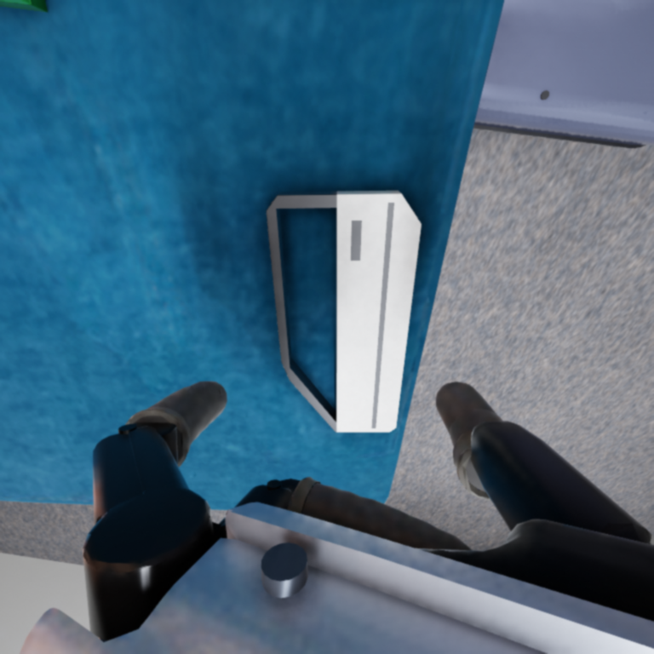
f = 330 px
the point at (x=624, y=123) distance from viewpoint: 523 mm
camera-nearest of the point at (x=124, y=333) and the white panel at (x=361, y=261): the white panel at (x=361, y=261)
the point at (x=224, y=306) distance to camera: 196 mm
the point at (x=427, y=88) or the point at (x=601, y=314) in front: the point at (x=427, y=88)
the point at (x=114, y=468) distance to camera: 72 mm
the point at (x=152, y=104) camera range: 147 mm
